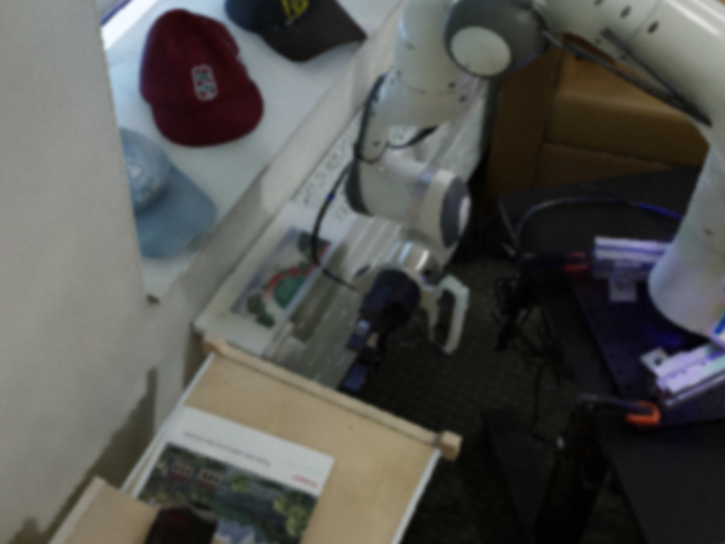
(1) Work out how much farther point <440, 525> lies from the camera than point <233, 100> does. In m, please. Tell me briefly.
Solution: Roughly 0.42 m farther from the camera.
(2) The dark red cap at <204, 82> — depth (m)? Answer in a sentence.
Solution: The depth is 1.73 m.
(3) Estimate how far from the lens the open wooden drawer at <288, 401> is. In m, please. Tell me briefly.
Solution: Looks like 1.52 m.
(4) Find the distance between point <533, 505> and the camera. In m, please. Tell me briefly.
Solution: Somewhere near 2.13 m.
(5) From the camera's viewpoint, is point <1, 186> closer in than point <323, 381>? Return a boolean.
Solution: True
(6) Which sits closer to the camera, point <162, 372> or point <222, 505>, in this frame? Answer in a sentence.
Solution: Point <222, 505> is the nearer one.
